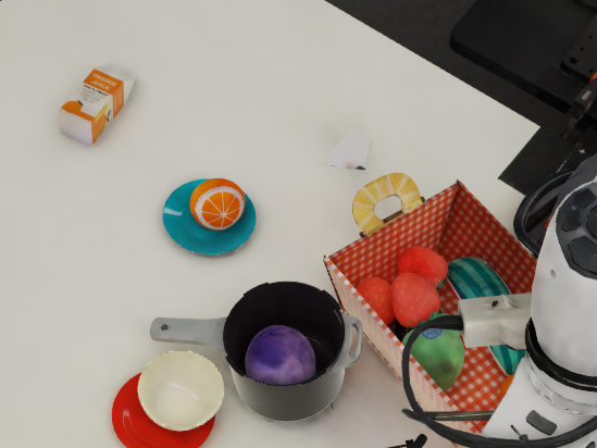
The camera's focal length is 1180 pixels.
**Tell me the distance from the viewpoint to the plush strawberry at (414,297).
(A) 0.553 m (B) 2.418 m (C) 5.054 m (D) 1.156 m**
D

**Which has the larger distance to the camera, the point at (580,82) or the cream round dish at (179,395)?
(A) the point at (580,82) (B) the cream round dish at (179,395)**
A

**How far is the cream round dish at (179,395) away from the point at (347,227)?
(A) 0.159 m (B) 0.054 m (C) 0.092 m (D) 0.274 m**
D

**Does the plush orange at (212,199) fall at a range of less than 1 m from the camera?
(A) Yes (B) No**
B

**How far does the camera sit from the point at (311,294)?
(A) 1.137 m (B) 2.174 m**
A

